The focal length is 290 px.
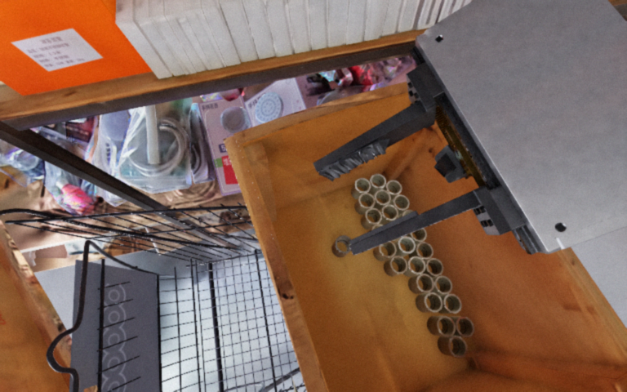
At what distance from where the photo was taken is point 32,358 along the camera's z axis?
359mm

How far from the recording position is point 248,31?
312mm

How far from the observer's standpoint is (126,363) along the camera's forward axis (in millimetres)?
466

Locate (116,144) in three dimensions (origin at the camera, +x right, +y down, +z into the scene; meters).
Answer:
(-0.494, -0.128, 0.738)

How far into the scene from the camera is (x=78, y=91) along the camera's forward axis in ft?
1.138

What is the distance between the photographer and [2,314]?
36.4 cm

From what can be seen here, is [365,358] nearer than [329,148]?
No

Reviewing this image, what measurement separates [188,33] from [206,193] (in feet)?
1.748

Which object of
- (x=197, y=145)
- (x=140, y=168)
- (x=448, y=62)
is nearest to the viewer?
(x=448, y=62)

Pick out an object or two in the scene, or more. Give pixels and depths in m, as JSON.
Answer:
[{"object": "dark rectangular plate", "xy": [102, 306], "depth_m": 0.424}, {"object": "white box", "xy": [356, 7], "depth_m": 0.308}]

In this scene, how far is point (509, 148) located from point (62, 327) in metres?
0.560

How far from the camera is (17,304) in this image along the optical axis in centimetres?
39.4

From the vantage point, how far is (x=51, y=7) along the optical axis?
26.2 centimetres

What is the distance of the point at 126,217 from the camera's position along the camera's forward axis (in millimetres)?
769

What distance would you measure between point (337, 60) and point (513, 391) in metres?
0.471

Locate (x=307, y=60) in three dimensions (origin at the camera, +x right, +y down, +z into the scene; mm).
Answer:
(-7, -162, 352)

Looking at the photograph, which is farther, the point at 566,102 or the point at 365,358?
the point at 365,358

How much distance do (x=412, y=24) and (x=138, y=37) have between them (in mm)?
299
